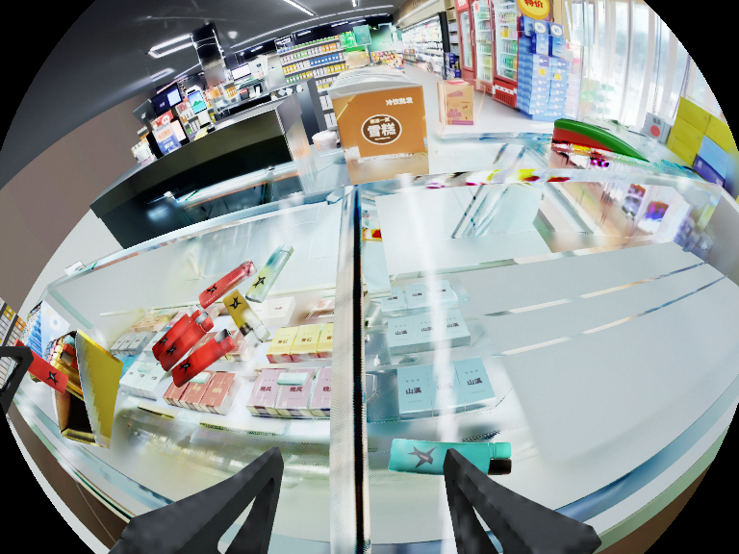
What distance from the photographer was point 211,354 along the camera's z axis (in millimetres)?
218

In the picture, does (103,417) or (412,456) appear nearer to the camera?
(412,456)

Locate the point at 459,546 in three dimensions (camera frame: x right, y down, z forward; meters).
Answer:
(0.036, 0.107, 0.063)

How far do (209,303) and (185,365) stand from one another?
3.16 inches

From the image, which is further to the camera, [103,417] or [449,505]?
[103,417]

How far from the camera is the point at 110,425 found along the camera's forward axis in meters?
0.172

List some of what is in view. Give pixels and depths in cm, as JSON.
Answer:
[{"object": "yellow lighter display box", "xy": [96, 398], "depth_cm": 16.9}, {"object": "teal yellow lighter", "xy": [264, 280], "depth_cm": 27.0}]

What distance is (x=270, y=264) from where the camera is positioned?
0.285 metres

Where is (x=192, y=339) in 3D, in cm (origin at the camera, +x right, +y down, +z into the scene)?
(-18.5, 6.5, 23.5)

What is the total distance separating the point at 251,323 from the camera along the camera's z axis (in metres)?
0.235

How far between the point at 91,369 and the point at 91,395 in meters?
0.031

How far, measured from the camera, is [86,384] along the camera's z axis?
161 millimetres

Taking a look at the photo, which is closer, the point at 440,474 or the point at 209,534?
the point at 209,534

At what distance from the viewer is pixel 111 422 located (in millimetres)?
176

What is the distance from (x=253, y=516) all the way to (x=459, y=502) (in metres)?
0.084

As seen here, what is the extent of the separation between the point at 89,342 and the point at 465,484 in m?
0.382

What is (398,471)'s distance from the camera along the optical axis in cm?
14.0

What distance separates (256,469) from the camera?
75 mm
